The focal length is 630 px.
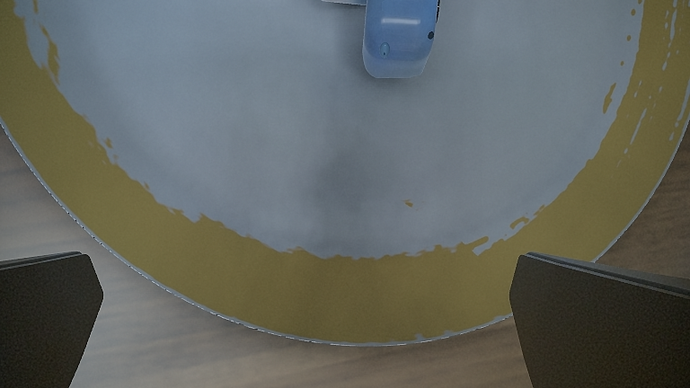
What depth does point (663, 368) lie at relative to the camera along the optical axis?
0.207ft

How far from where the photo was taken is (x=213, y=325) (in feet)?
0.677

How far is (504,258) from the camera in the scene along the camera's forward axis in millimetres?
224

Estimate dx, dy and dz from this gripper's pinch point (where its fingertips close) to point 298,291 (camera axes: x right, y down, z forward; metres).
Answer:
(-0.008, 0.017, 0.090)

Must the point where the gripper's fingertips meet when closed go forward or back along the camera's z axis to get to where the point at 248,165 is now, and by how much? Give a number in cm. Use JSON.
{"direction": "forward", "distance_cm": 9.5}

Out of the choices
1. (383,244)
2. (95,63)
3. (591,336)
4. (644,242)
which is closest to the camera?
(591,336)

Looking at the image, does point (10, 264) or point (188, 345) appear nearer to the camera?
point (10, 264)

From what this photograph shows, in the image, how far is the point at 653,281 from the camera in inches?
2.65

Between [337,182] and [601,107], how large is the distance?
0.357 ft

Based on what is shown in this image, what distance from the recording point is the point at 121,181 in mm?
192

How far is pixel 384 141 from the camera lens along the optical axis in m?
0.221

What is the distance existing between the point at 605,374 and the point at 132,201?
151 mm

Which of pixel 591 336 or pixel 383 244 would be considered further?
pixel 383 244

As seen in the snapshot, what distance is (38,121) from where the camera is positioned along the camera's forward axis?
0.598ft

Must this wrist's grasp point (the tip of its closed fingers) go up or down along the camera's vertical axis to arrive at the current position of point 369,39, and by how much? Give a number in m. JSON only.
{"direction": "up", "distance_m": 0.057}

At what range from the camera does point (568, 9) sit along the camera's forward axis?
242mm

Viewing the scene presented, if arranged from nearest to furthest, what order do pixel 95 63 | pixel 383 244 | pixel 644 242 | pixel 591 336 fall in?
1. pixel 591 336
2. pixel 95 63
3. pixel 383 244
4. pixel 644 242

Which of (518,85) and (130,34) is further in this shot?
(518,85)

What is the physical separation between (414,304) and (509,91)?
0.285 feet

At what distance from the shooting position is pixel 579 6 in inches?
9.59

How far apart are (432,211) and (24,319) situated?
156 mm

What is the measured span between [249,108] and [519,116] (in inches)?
3.94

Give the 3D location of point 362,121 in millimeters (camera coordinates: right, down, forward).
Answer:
(6, -25, 219)

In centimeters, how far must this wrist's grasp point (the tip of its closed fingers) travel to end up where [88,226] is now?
9.6

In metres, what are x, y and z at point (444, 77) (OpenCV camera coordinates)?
(0.036, -0.042, 0.228)

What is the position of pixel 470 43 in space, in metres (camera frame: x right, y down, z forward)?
(0.046, -0.055, 0.231)

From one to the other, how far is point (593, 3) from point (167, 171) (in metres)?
0.172
